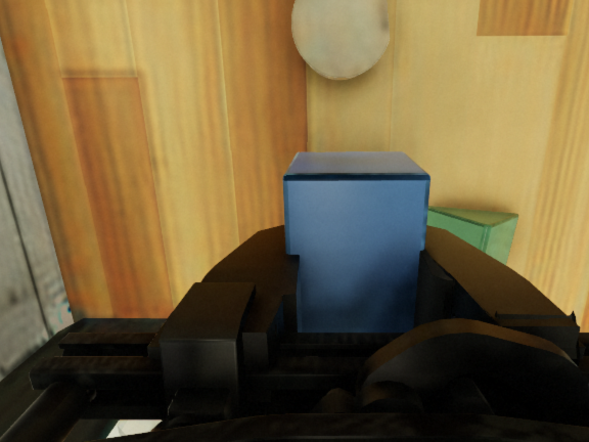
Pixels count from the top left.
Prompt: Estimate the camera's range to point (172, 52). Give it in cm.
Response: 14.2

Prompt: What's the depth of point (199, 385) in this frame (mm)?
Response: 54

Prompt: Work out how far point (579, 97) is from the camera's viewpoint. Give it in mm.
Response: 133

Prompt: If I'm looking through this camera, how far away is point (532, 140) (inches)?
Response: 5.5

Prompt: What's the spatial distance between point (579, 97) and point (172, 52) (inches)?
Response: 5.8

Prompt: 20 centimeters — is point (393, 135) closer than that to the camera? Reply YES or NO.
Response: YES

